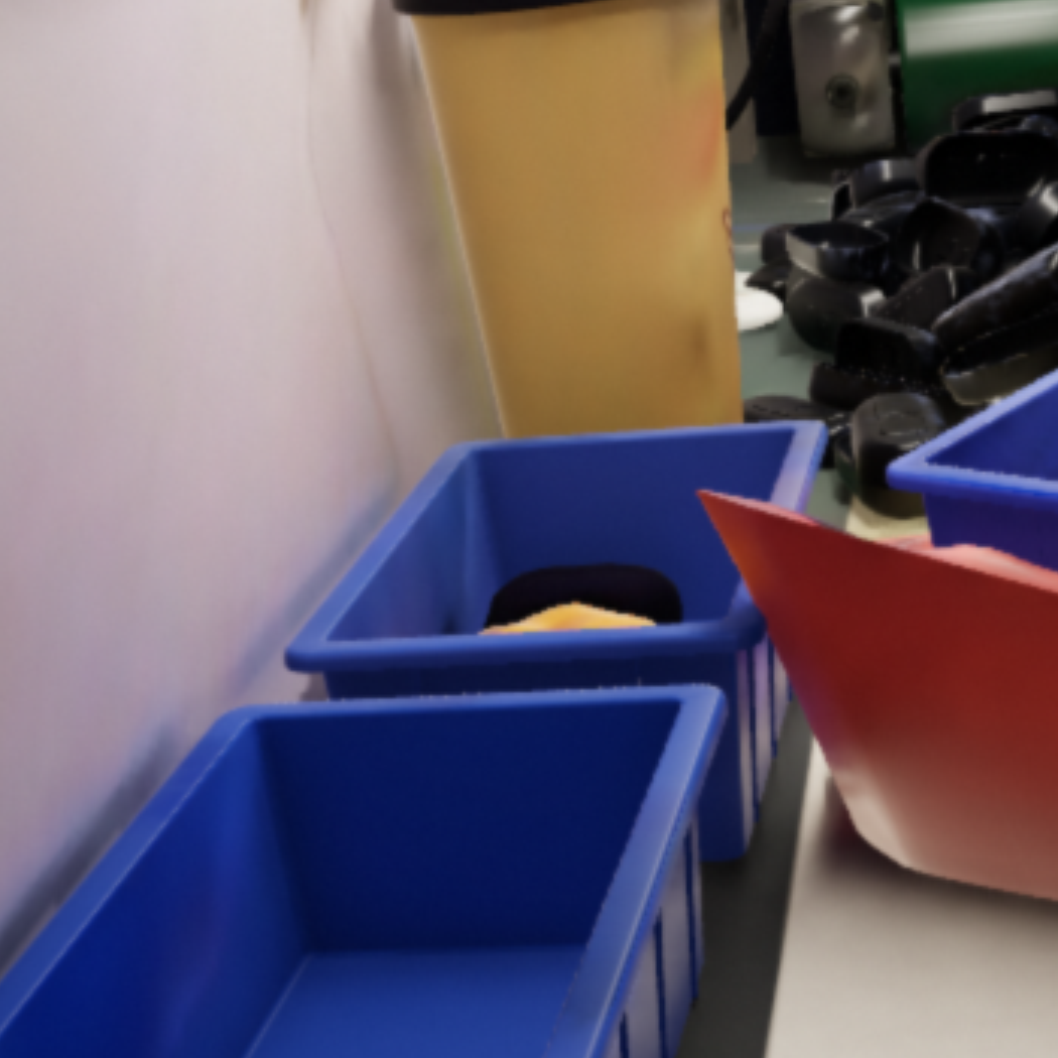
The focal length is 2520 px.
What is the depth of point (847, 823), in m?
0.533
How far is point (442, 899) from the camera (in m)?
0.486
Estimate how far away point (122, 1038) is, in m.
0.409
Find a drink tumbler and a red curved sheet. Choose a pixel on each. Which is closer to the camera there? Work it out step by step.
Drink tumbler: pixel (600, 288), depth ≈ 66.0 cm
Red curved sheet: pixel (1035, 678), depth ≈ 45.8 cm
Depths: 45.8 < 66.0
Closer: red curved sheet
